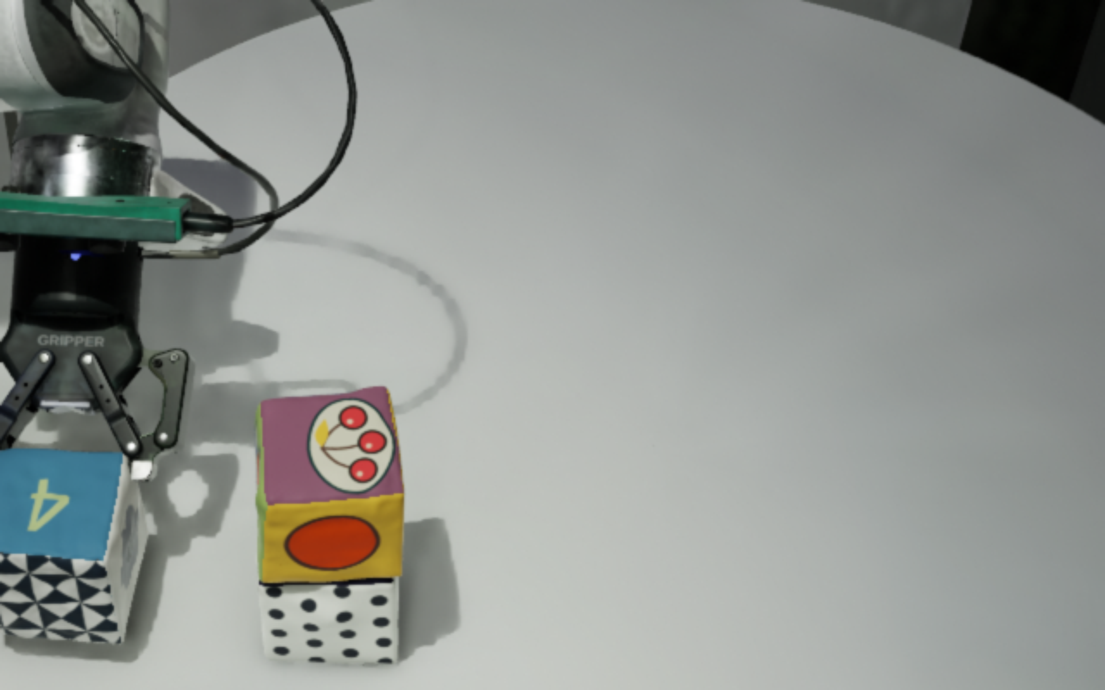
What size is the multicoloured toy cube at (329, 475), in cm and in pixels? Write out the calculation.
Physical size: about 10.5 cm
Endpoints: (327, 395), (332, 581)
Size in the image = sqrt((332 - 327)^2 + (581 - 395)^2) = 186 px
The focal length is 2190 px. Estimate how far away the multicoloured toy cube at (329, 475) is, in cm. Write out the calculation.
Depth = focal length * physical size / size in the image = 2190 * 10.5 / 186 = 123.6 cm
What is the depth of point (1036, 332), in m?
1.52
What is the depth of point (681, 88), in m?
1.67
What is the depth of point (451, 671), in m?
1.30
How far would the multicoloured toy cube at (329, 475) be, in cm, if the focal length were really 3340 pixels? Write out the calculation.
Depth = focal length * physical size / size in the image = 3340 * 10.5 / 186 = 188.5 cm
